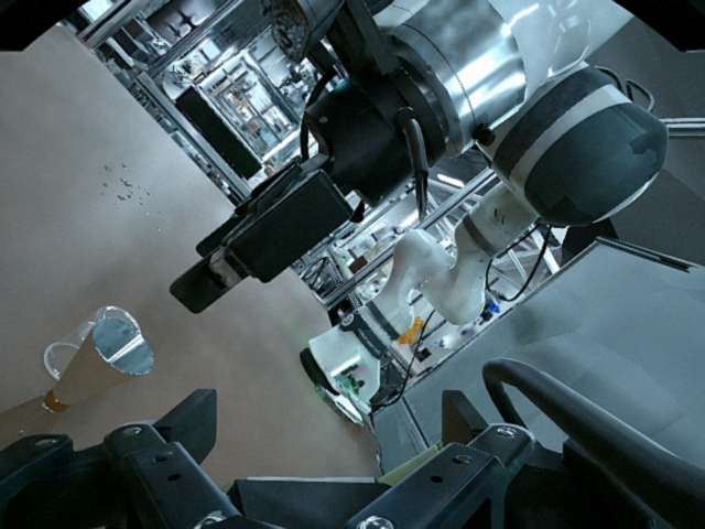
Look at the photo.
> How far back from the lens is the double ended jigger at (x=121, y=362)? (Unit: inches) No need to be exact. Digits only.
10
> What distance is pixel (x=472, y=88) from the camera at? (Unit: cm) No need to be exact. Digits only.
21
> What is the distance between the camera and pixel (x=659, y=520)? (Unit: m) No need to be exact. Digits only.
0.07
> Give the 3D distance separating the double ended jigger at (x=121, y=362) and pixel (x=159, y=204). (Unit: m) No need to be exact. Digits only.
0.63
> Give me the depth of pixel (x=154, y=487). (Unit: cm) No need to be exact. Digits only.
7
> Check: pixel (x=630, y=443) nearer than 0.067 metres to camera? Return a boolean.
true
